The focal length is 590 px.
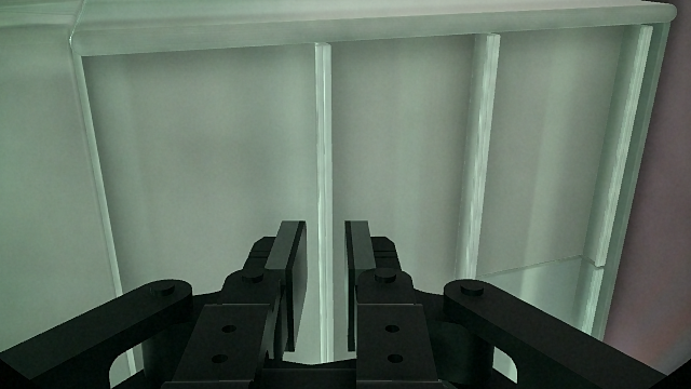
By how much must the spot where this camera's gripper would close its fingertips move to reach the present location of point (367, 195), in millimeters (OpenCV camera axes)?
(14, -19, 40)

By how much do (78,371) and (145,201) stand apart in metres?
0.08

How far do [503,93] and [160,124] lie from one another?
120 mm

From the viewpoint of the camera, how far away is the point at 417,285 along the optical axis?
9.16 inches

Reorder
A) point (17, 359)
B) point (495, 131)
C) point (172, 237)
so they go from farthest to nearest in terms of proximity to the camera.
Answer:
point (495, 131)
point (172, 237)
point (17, 359)

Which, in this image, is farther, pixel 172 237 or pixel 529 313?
pixel 172 237

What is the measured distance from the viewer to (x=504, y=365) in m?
0.27

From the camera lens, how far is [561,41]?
21.3cm

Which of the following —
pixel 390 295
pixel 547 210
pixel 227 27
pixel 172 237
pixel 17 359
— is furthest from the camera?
pixel 547 210

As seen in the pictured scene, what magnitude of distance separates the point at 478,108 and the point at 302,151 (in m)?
0.06

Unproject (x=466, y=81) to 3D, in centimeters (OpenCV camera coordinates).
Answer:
(4.3, -4.0, 20.6)

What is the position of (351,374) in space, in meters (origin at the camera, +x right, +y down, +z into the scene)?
(0.001, 0.030, 0.098)

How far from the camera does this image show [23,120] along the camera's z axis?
15.4 centimetres

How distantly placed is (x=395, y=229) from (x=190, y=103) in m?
0.09

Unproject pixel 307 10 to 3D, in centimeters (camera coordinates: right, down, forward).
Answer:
(-1.3, -6.1, 19.5)

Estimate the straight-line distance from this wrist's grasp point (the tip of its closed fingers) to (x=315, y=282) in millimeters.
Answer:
45

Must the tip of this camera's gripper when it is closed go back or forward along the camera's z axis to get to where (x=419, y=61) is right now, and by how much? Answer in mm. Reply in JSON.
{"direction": "forward", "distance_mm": 27}

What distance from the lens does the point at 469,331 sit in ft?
0.40

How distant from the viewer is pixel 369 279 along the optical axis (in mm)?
130

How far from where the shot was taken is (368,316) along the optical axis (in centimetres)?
10.4

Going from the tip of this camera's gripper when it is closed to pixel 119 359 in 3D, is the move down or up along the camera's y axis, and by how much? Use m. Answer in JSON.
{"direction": "down", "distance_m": 0.034}

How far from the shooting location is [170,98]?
0.17 metres

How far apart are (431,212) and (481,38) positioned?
0.214ft

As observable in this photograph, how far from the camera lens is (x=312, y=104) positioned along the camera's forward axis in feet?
0.61

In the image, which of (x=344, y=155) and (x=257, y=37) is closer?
(x=257, y=37)

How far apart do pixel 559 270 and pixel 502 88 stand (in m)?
0.09
